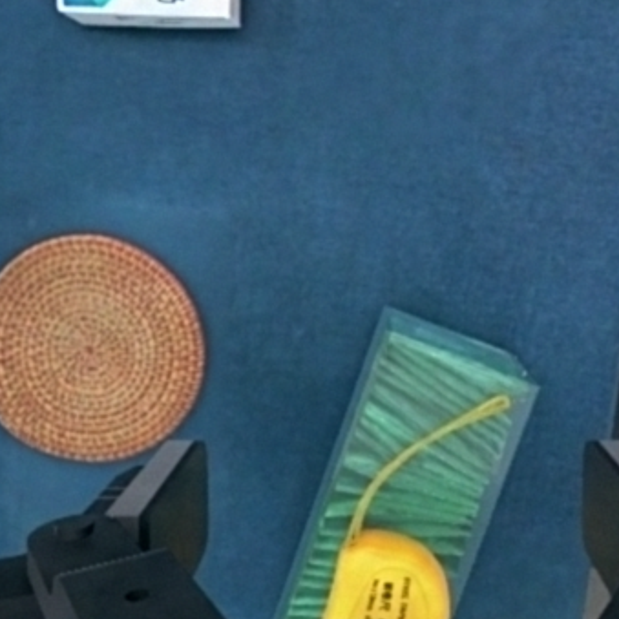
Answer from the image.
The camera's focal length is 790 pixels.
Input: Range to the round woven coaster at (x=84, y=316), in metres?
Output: Looks like 0.55m.
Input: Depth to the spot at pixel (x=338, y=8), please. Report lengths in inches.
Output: The spot at pixel (x=338, y=8) sits about 20in away.
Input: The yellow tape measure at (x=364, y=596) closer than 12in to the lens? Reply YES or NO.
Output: NO
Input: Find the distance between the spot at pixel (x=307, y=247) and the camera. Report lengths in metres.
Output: Close to 0.53m.
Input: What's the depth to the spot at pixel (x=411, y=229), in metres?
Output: Roughly 0.52m.
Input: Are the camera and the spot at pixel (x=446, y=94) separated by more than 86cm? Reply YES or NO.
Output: NO
